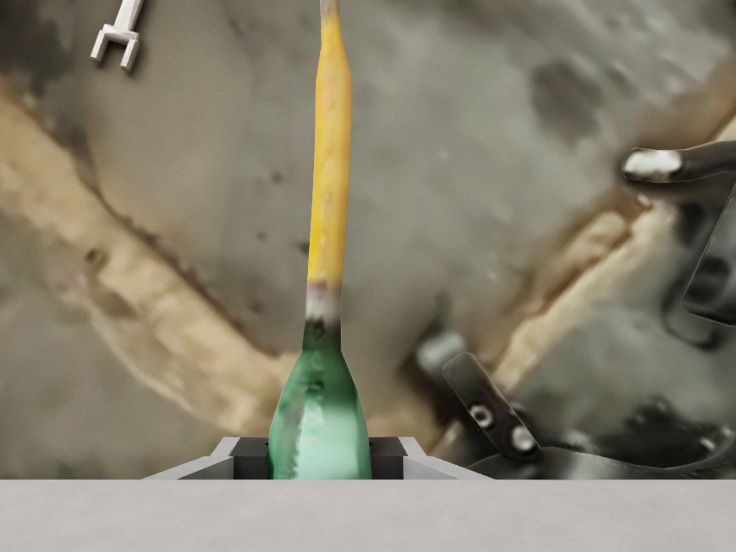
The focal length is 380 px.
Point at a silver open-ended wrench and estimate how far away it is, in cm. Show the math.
Pixel: (118, 31)
Edges: (103, 25), (139, 38)
Size in pixels = √((139 − 103)² + (38 − 25)²) = 38 px
Real size ≈ 1.8 cm
Depth = focal length × real size ÷ size in pixels = 380 × 1.8 ÷ 38 = 18.0 cm
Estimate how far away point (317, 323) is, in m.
0.101
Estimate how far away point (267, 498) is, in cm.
5.8
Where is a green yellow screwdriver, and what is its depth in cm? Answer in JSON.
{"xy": [312, 403], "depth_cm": 9.6}
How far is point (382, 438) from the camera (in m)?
0.110
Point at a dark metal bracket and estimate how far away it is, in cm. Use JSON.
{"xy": [727, 297], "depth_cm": 14.6}
